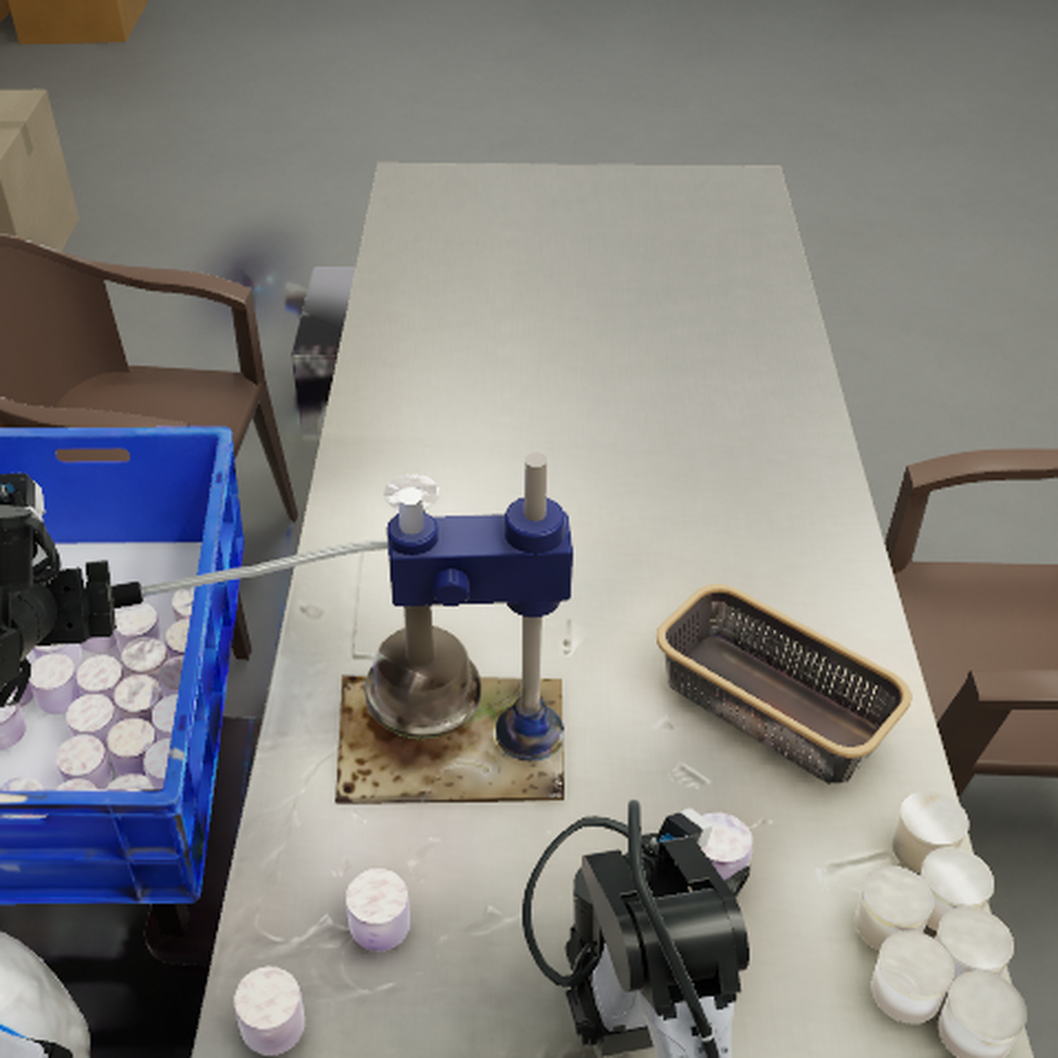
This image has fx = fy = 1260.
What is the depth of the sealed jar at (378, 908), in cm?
124.5
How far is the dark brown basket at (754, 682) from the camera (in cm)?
140.9
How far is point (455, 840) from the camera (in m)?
1.38
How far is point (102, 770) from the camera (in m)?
1.62
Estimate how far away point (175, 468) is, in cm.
186.8
